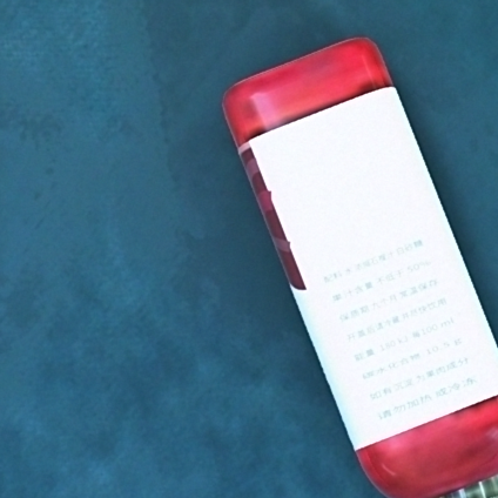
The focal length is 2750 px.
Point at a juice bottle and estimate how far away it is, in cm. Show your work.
Location: (408, 430)
Edge pixels: (303, 319), (461, 256)
Apparent span = sqrt((461 - 303)^2 + (319 - 256)^2) = 170 px
Physical span: about 5.8 cm
Depth = focal length * physical span / apparent span = 2750 * 5.8 / 170 = 93.8 cm
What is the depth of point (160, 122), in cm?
99.4
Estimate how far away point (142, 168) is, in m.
0.993
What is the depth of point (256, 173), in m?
0.937
